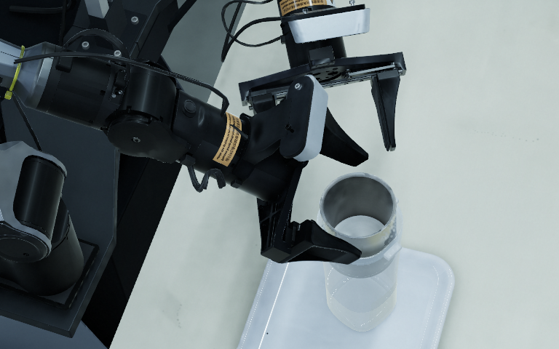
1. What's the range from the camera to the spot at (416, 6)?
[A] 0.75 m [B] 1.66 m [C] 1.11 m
B
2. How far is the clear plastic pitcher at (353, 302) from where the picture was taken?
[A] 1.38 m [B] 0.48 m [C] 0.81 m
A
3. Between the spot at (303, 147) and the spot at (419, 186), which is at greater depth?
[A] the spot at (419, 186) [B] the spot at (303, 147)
A
